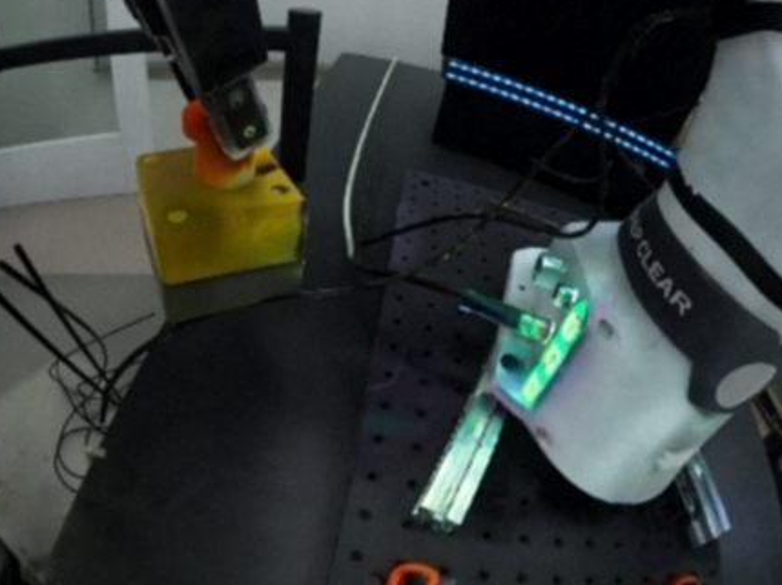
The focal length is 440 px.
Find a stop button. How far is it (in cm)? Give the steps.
Location: (226, 261)
Edges: (142, 222), (293, 185)
Span in pixels = √((293 − 142)² + (222 − 185)²) = 155 px
Physical span ≈ 7.4 cm
Depth = focal length × physical span / span in pixels = 440 × 7.4 / 155 = 21.0 cm
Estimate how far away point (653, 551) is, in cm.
20.9
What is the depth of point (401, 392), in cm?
29.0
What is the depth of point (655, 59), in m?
0.375
